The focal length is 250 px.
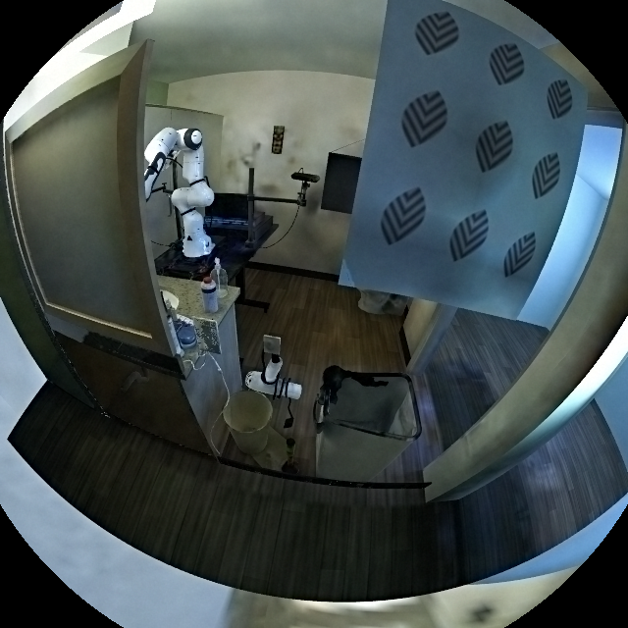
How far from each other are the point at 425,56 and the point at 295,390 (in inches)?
34.45

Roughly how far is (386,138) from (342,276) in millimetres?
263

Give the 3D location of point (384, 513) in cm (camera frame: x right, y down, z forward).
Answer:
(39.8, 113.2, 108.3)

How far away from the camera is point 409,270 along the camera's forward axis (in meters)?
0.455

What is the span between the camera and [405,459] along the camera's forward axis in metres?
1.380

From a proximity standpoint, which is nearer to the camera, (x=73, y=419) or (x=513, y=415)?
(x=513, y=415)

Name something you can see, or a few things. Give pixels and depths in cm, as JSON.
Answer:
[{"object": "beige trash bin", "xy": [245, 428], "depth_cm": 139.4}, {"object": "grey laundry hamper", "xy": [374, 420], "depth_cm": 128.3}]

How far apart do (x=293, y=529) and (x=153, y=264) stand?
4.459ft

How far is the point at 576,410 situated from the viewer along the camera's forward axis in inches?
20.91

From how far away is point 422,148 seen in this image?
1.064ft

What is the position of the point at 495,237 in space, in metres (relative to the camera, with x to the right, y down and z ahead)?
(0.348, -0.146, 0.385)

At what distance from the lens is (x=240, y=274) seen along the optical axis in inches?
87.29

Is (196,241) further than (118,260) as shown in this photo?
Yes

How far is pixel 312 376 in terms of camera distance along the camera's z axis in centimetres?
189.2

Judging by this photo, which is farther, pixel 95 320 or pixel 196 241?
pixel 196 241

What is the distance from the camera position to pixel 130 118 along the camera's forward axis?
30.1 centimetres

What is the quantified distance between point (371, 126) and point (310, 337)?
200.7 cm

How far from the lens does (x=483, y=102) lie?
0.816 feet
